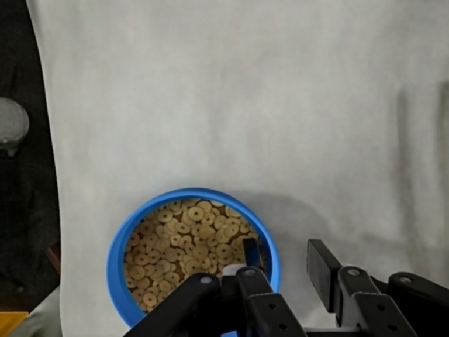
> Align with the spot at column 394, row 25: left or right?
right
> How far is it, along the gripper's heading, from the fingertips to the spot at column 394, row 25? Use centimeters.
approximately 3.2 centimeters
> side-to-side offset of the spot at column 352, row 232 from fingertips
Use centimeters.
5.6 centimeters right
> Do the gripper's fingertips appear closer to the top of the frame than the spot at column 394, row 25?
no
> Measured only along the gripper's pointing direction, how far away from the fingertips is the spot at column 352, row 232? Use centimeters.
approximately 3.4 centimeters
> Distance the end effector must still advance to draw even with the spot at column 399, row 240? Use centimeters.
approximately 2.9 centimeters
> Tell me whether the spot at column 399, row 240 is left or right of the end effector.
right
